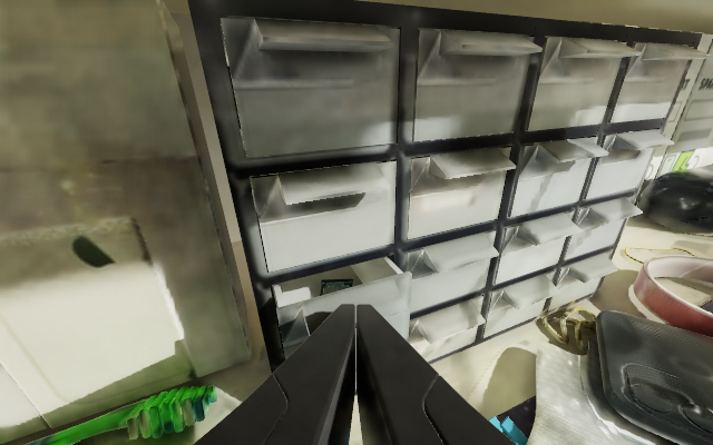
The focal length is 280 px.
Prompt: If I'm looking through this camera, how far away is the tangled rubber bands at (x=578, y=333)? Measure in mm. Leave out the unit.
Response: 152

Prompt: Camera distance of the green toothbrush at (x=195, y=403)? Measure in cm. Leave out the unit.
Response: 11.5

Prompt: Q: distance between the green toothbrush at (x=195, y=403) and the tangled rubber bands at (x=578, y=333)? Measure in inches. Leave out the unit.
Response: 7.6

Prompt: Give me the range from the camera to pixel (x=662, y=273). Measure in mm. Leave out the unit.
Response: 199

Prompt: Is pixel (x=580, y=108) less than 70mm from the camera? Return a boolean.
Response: False

